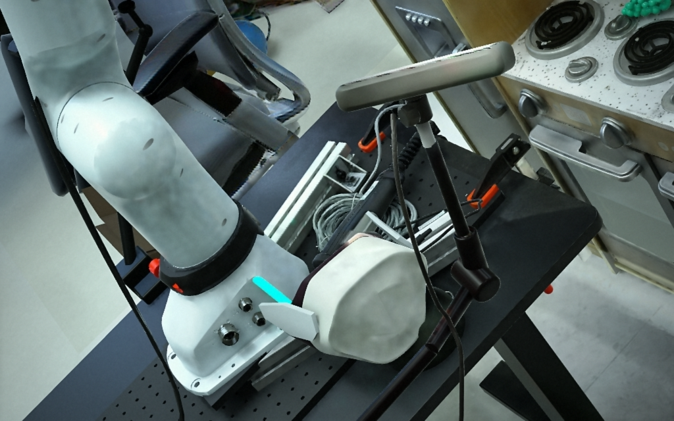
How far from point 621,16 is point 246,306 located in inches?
31.21

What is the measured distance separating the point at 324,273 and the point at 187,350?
0.809ft

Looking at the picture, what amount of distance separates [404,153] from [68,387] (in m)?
0.618

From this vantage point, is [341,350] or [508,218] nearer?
[341,350]

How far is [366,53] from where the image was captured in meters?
3.294

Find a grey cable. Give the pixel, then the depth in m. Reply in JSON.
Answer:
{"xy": [341, 200], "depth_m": 1.596}

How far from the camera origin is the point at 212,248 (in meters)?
1.390

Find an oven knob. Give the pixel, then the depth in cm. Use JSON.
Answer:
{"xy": [609, 132], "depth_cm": 173.1}

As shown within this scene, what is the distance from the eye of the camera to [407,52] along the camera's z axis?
216.7 centimetres

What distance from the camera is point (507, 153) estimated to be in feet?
4.824

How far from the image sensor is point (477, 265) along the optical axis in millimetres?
1200

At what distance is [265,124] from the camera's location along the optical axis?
231.8 centimetres

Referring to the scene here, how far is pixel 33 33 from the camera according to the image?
47.66 inches

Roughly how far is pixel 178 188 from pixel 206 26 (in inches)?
35.59

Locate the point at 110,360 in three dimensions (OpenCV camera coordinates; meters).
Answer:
(-0.336, 0.223, 1.712)

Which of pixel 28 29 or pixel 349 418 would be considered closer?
pixel 28 29

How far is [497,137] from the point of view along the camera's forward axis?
2179 millimetres

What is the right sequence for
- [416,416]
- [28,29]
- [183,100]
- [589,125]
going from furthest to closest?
[183,100] → [589,125] → [416,416] → [28,29]

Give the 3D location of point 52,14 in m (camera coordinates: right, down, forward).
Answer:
(-0.295, -0.204, 1.198)
